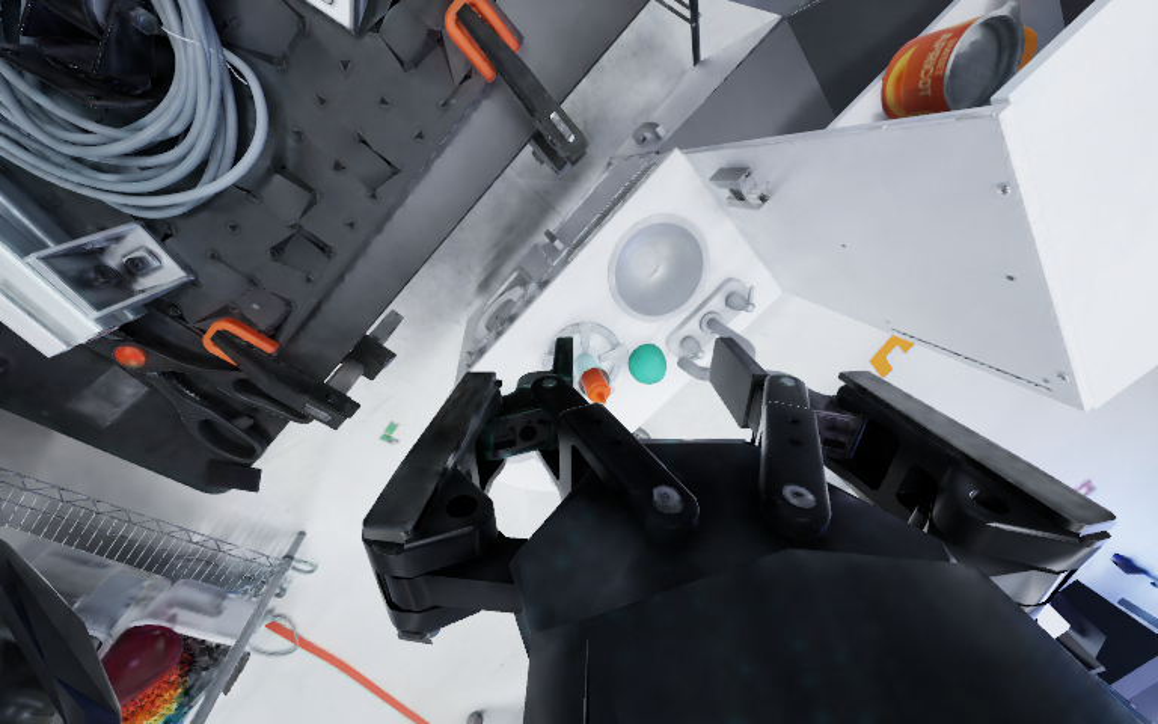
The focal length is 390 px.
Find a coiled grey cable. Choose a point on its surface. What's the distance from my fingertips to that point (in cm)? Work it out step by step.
Where the fingertips would meet: at (640, 352), depth ≈ 17.3 cm
Coiled grey cable: at (208, 119), depth ≈ 21.5 cm
Forward = object depth - fingertip depth = 21.5 - 17.3 = 4.2 cm
Right of the fingertips ≈ -23.0 cm
Down from the fingertips ≈ -12.9 cm
Distance = √(forward² + right² + down²) = √(4.2² + (-23.0)² + (-12.9)²) = 26.7 cm
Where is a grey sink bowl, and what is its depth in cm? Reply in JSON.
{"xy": [659, 270], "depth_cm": 66.7}
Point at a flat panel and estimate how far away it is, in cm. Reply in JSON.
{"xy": [688, 94], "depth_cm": 70.1}
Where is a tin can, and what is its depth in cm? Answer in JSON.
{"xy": [920, 89], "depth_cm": 31.4}
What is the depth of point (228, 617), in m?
1.025
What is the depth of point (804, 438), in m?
0.091
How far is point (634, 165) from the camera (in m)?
0.667
